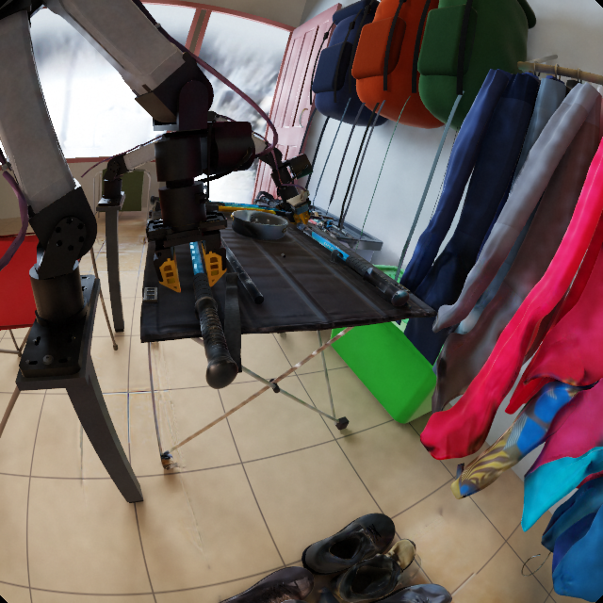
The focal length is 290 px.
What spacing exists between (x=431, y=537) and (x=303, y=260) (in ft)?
2.669

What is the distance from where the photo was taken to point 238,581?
1.303ft

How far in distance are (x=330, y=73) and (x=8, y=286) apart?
4.678 ft

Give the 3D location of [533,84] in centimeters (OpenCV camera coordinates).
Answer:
(44.3, -41.4, 31.2)

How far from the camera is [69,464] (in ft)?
1.618

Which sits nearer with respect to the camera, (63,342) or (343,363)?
(63,342)

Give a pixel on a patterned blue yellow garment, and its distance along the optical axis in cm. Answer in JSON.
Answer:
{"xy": [524, 427], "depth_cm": 33.8}

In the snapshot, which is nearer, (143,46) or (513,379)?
(143,46)

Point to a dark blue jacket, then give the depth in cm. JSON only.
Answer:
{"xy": [428, 248], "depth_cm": 59.0}

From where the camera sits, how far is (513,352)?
358 millimetres

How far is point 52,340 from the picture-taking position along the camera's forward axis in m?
0.221

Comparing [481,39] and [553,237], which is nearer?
[553,237]

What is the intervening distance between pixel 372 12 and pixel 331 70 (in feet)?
1.280

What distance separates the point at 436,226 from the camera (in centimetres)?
55.5

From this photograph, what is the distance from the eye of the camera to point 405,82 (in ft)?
2.452

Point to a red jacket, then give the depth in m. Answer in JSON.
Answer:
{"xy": [469, 430], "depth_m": 0.432}

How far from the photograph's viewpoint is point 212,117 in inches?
26.99

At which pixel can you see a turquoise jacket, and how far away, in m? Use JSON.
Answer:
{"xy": [553, 474], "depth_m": 0.258}

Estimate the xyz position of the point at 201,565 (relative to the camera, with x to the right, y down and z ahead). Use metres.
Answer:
(-0.214, 0.564, 0.409)

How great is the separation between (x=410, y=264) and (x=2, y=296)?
0.903 meters

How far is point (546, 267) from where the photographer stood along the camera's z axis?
374 mm
